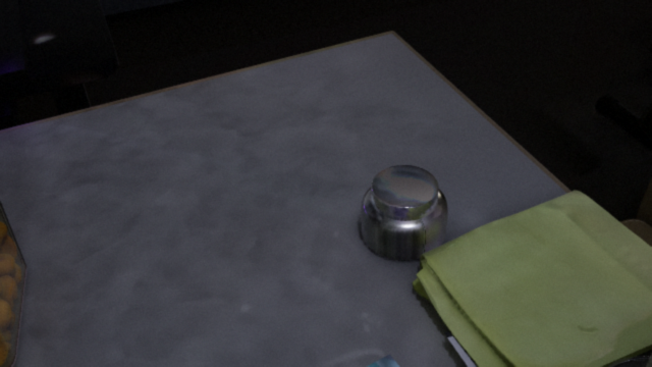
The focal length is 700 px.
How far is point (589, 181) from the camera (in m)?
1.86
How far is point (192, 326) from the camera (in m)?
0.60
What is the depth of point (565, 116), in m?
2.10
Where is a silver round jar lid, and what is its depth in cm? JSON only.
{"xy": [414, 193], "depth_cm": 62.7}
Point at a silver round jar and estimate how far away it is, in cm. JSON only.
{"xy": [394, 242], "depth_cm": 62.8}
